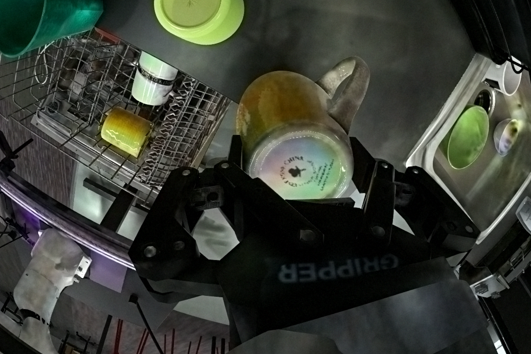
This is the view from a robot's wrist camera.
Left of the end effector or right of it, where's the green cup near column 21, row 12?
left

Left of the end effector or right of it, where's the black dish rack near column 474, row 16?
right

Left of the end effector or right of it, where's the light green cup near column 178, row 2?
left

Say the depth of the light green cup near column 178, row 2. Answer in centimetres. Leave out the unit.
14.2

remaining fingertip advance to the black dish rack near column 474, row 16 in centimetres? Leave out the unit.
7.3

How much more forward travel do the fingers need to be level with the green cup near column 21, row 12 in centimetres? Leave out the unit.
3.4

